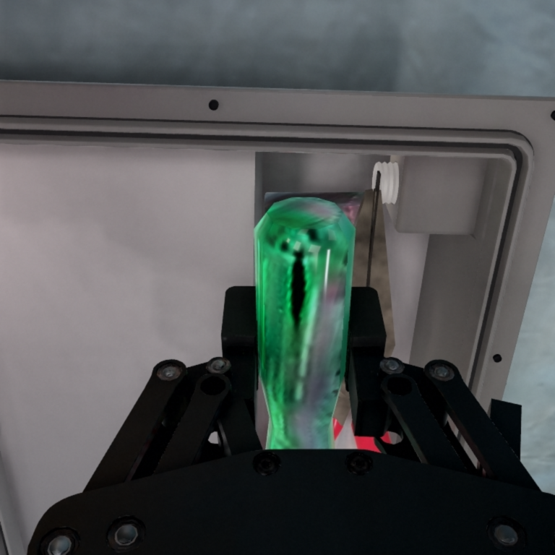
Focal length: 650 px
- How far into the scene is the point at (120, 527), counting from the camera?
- That's 104 mm.
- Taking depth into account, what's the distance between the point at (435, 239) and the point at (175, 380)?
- Looks like 102 mm.
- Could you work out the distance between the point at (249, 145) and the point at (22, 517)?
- Estimated: 158 mm.
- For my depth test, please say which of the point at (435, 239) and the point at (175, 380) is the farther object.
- I think the point at (435, 239).
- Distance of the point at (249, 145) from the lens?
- Around 155 mm.
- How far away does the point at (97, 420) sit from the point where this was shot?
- Depth: 205 mm.
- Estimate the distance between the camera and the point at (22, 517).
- Maybe 227 mm.
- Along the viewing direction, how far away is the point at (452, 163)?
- Around 171 mm.
